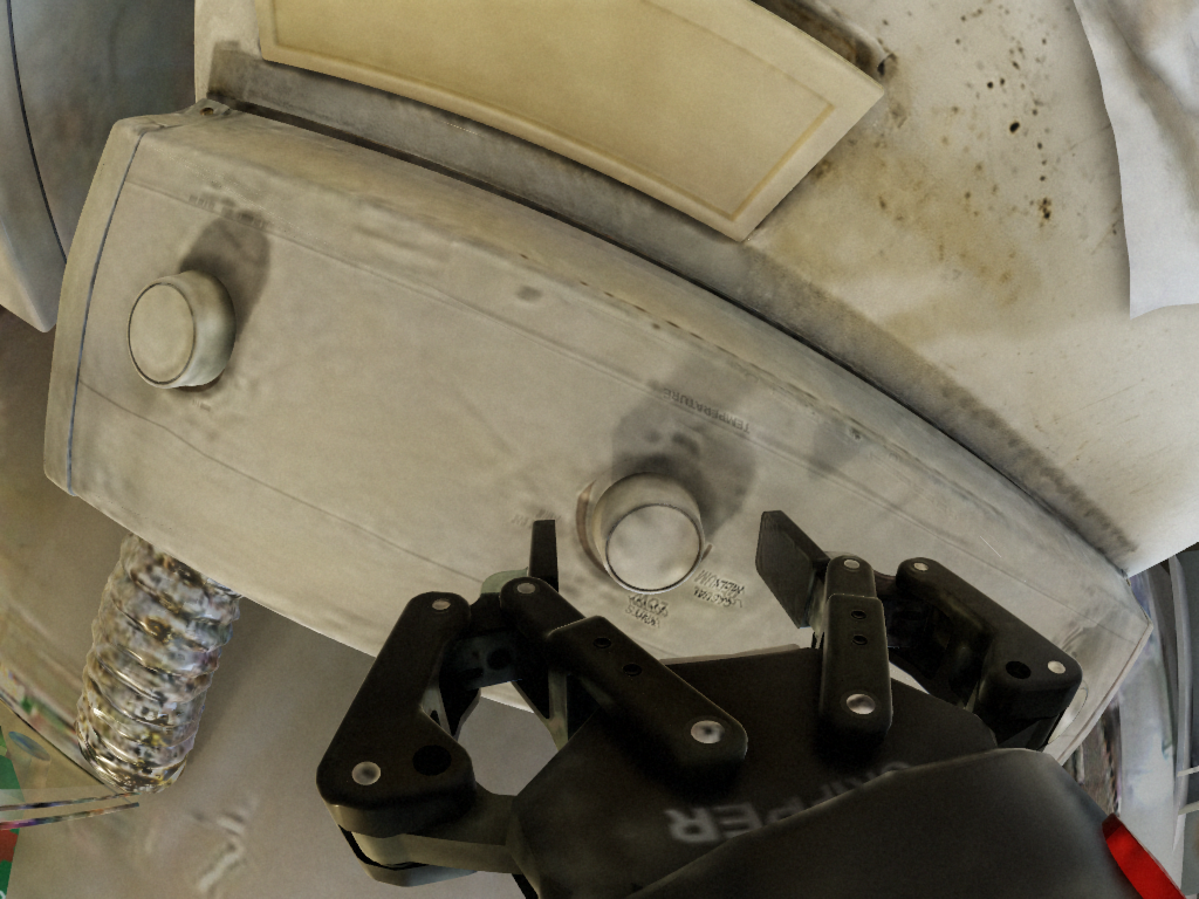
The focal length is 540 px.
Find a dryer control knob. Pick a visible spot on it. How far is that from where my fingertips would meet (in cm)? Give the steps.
Where the fingertips would meet: pixel (658, 535), depth ~ 17.1 cm
Dryer control knob: pixel (641, 522), depth ~ 16.7 cm
Ahead = object depth - fingertip depth = 16.7 - 17.1 = -0.4 cm
Right of the fingertips ~ -0.6 cm
Down from the fingertips ~ -0.5 cm
Distance = sqrt(ahead**2 + right**2 + down**2) = sqrt((-0.4)**2 + (-0.6)**2 + (-0.5)**2) = 0.9 cm
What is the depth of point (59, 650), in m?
0.303
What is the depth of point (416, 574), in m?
0.186
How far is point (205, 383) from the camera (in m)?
0.158
